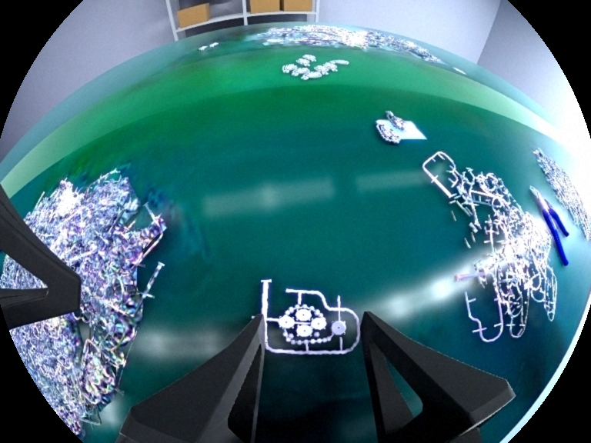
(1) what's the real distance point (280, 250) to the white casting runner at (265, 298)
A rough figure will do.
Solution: Approx. 3 cm.
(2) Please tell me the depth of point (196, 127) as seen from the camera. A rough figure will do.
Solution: Approx. 18 cm.
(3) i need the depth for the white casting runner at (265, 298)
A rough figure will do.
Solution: Approx. 11 cm.
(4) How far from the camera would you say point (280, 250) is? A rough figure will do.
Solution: Approx. 12 cm.
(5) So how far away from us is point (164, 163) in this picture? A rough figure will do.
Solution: Approx. 16 cm.
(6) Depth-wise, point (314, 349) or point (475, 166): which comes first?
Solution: Point (314, 349).
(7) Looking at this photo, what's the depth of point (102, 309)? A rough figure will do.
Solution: Approx. 8 cm.
